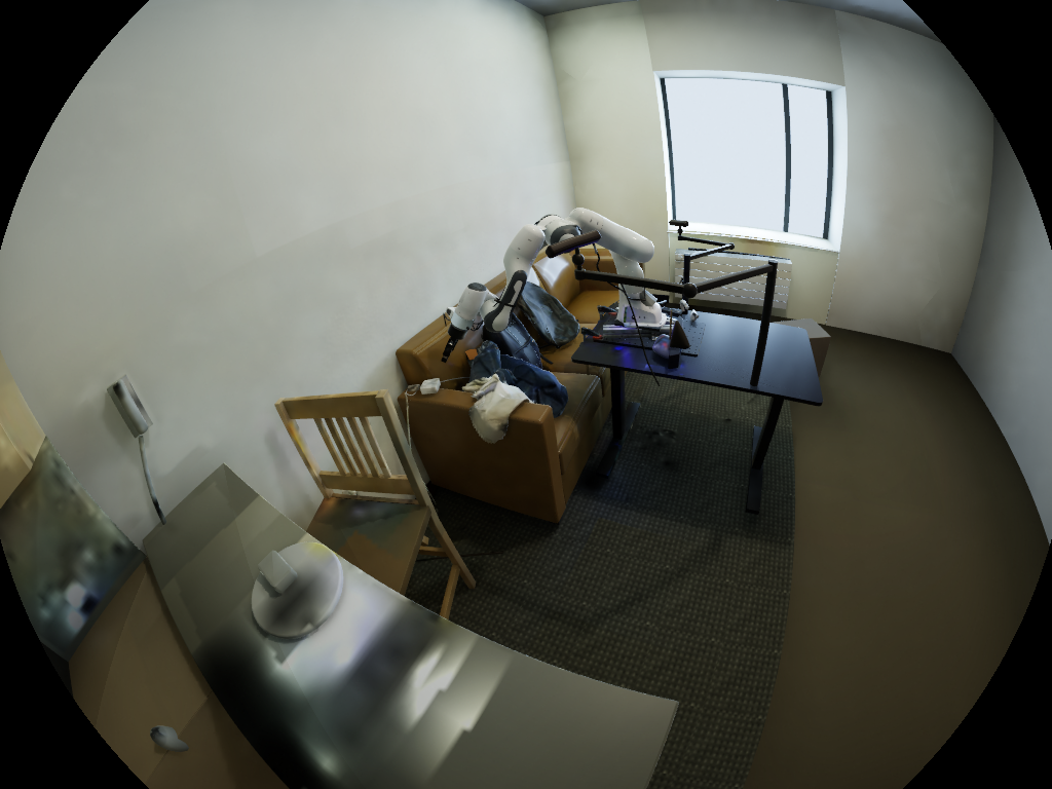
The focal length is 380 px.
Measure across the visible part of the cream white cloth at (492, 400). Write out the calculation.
Actual span ≈ 22.1 cm
Endpoints: (472, 424), (508, 384)
Apparent span = sqrt((508 - 472)^2 + (424 - 384)^2) = 54 px
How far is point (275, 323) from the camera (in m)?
1.063
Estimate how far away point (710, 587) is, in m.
1.301
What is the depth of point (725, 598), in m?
1.240
